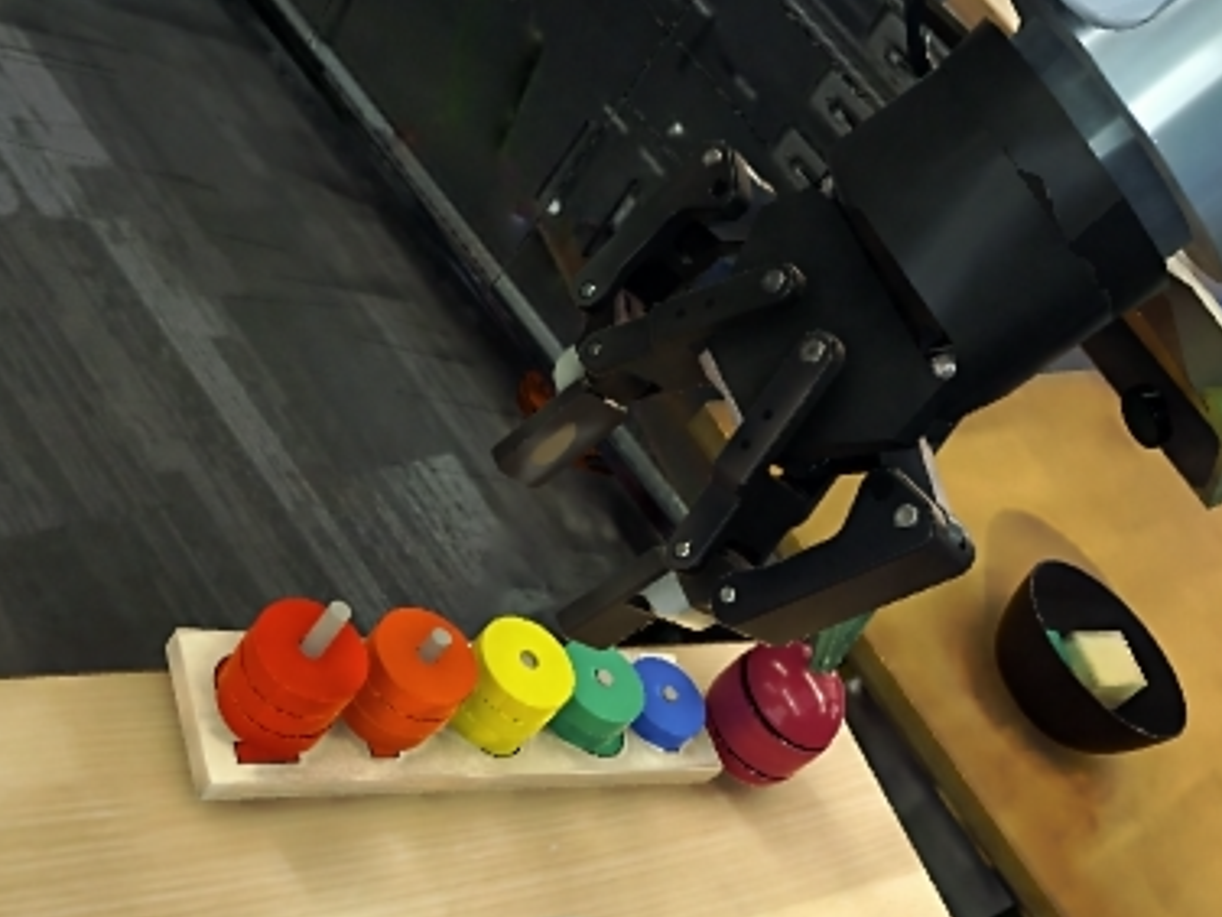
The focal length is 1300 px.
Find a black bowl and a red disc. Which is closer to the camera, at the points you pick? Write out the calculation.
Black bowl: at (1057, 717), depth ≈ 98.9 cm
Red disc: at (349, 658), depth ≈ 39.4 cm
Depths: 39.4 < 98.9
Closer to the camera: red disc
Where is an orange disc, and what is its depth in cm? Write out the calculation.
Position in the image: (391, 635)
Edge pixels: (380, 624), (461, 705)
Size in pixels = sqrt((461 - 380)^2 + (705 - 624)^2) = 115 px
Physical size ≈ 3.6 cm
Depth = focal length * physical size / size in pixels = 1300 * 3.6 / 115 = 40.7 cm
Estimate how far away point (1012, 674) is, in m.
1.011
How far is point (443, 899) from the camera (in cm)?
41.7
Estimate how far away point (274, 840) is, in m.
0.394
